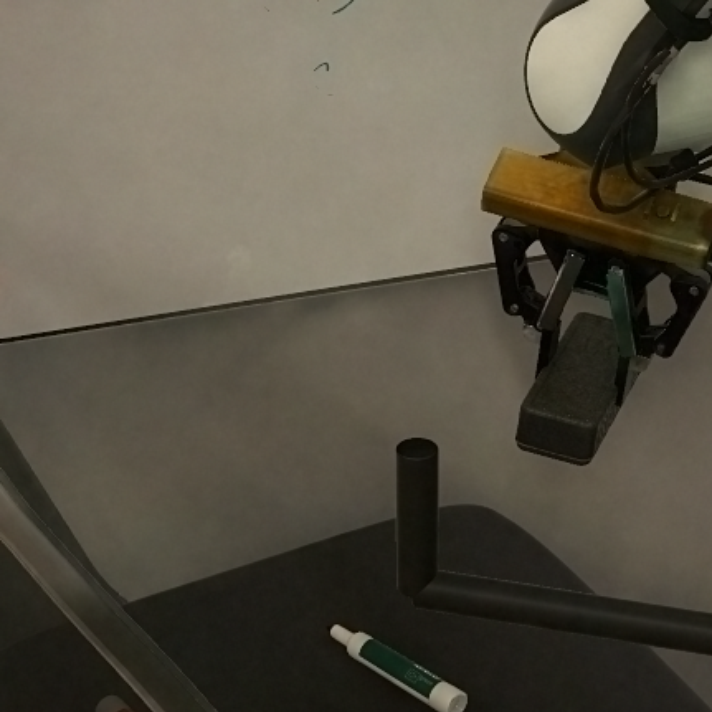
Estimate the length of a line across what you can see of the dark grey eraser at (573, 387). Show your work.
Real size: about 5.5 cm
Edges: (542, 370), (617, 412)
Apparent size = sqrt((617 - 542)^2 + (412 - 370)^2) = 86 px
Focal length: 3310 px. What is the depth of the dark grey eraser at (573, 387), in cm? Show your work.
Distance from the camera = focal length * real size / apparent size = 3310 * 5.5 / 86 = 211.7 cm
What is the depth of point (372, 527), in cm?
221.7
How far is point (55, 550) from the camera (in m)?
1.551
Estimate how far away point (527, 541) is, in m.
2.223
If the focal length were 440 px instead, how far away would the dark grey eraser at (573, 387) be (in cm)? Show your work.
Distance from the camera = focal length * real size / apparent size = 440 * 5.5 / 86 = 28.1 cm
